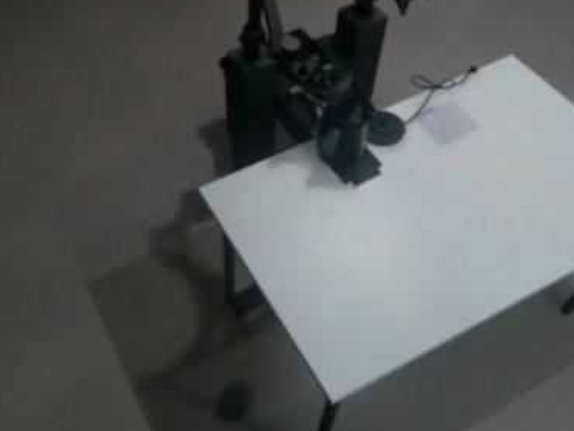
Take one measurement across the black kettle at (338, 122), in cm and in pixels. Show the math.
Physical span ≈ 18.8 cm
Edges: (312, 132), (368, 111)
Span in pixels = sqrt((368 - 312)^2 + (132 - 111)^2) = 60 px
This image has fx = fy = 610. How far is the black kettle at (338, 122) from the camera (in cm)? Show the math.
Distance = focal length * physical span / span in pixels = 610 * 18.8 / 60 = 191.1 cm
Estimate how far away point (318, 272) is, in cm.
171.6
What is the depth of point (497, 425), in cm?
218.3
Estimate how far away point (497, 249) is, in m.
1.734
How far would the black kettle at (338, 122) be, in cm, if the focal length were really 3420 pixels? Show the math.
Distance = focal length * physical span / span in pixels = 3420 * 18.8 / 60 = 1071.6 cm
